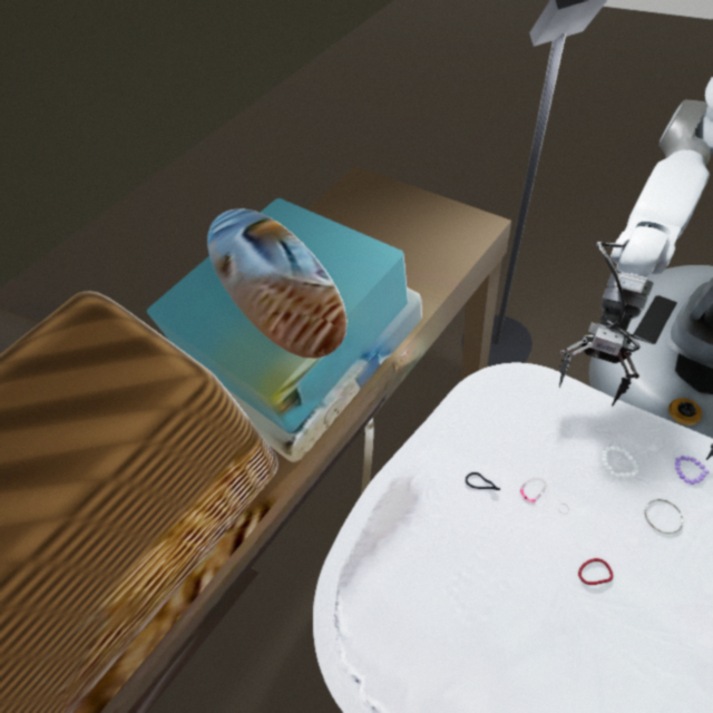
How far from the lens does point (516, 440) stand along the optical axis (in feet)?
3.431

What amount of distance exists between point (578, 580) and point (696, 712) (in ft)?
0.758

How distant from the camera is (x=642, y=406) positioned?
4.131ft

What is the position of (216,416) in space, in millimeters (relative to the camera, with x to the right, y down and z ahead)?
(-175, 75, 600)

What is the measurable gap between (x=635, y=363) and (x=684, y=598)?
0.633m

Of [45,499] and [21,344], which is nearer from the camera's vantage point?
[45,499]

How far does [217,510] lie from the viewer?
0.698 metres

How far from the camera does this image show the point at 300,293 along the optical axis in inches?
28.39

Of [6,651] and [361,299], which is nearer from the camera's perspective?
[6,651]

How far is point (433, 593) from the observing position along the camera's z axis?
906 millimetres

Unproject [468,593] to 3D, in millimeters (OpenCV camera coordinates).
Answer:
(209, 443, 896)

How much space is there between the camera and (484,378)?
45.46 inches

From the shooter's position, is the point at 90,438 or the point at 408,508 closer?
the point at 90,438

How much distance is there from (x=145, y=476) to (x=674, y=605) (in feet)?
2.923

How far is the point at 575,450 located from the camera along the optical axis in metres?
1.016

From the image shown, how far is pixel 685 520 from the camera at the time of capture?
90.5 cm

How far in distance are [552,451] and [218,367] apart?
71.4cm
